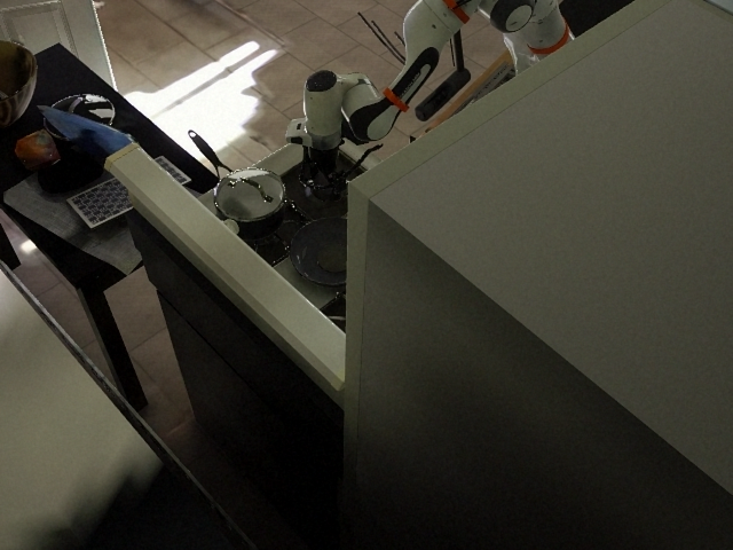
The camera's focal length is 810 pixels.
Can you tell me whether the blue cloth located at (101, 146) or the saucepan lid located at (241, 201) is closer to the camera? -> the saucepan lid
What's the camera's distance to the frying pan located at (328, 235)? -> 1.99 metres
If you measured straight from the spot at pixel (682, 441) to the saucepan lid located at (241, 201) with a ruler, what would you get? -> 1.28 metres
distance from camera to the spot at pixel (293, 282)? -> 1.91 metres
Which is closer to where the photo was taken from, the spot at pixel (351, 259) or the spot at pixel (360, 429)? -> the spot at pixel (351, 259)
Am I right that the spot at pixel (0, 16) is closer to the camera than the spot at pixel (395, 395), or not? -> nope
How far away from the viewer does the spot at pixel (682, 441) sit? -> 0.80 metres
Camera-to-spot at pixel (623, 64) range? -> 1.17 metres
